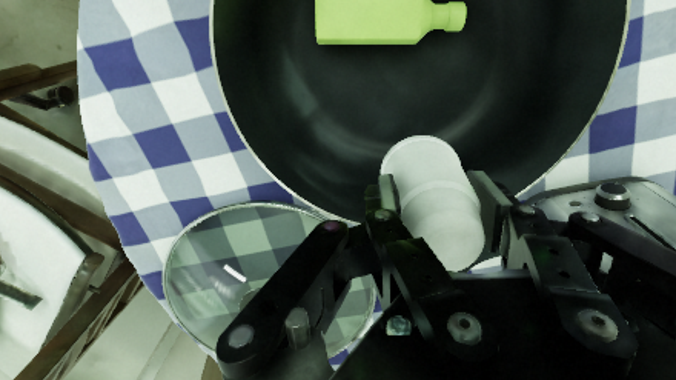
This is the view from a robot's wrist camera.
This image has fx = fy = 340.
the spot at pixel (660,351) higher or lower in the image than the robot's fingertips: lower
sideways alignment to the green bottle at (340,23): left: 5.0 cm
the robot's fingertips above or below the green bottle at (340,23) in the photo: below
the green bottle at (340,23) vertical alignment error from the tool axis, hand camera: up: 7.6 cm
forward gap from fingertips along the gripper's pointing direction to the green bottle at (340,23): 13.0 cm
